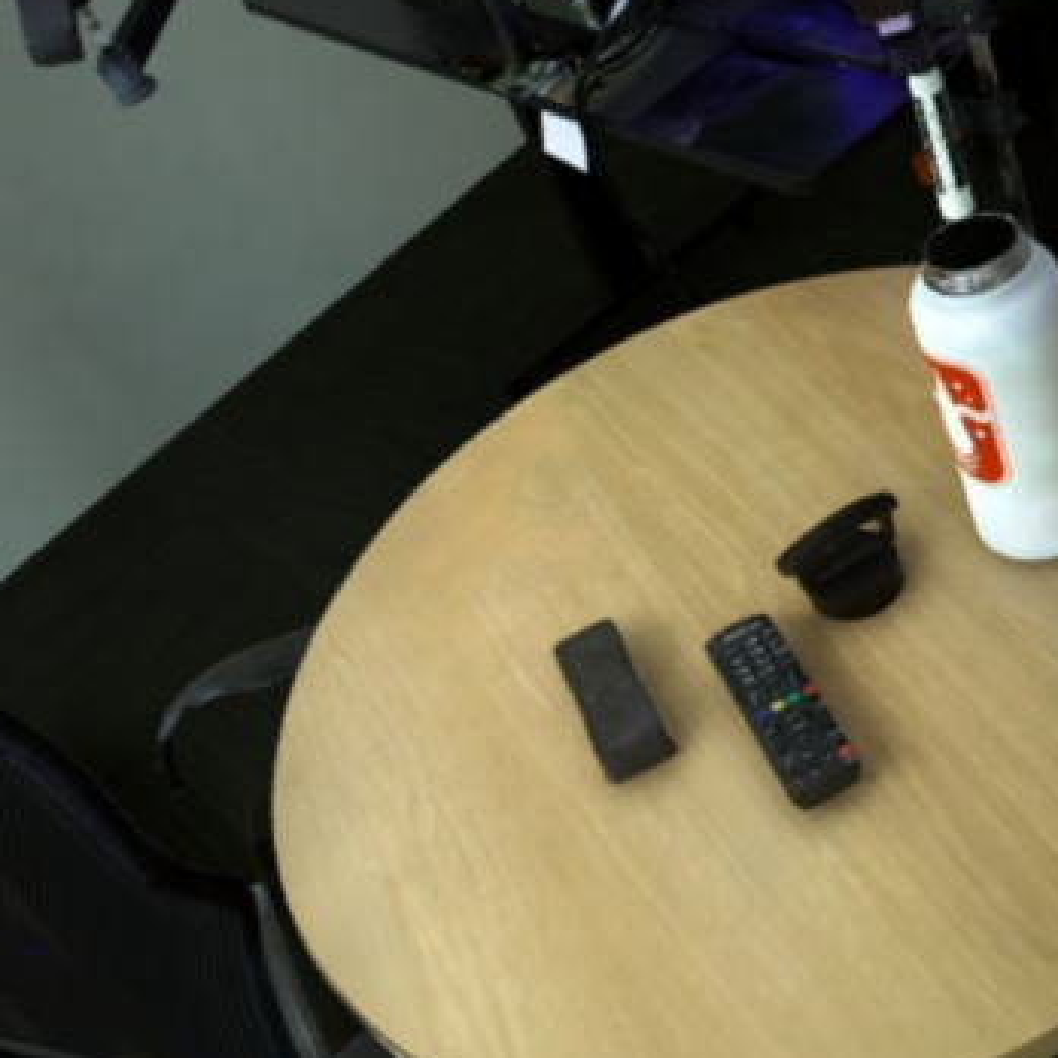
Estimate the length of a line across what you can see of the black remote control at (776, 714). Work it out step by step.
Actual size: about 4.9 cm
Edge pixels: (750, 729), (817, 691)
Size in the image = sqrt((817 - 750)^2 + (729 - 691)^2) = 77 px
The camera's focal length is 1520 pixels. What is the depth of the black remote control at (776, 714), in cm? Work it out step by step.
Depth = focal length * actual size / size in the image = 1520 * 4.9 / 77 = 96.7 cm
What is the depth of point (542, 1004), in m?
0.91
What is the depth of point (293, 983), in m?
1.37
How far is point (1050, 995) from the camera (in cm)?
80.2
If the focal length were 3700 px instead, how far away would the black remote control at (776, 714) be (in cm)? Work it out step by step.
Depth = focal length * actual size / size in the image = 3700 * 4.9 / 77 = 235.5 cm
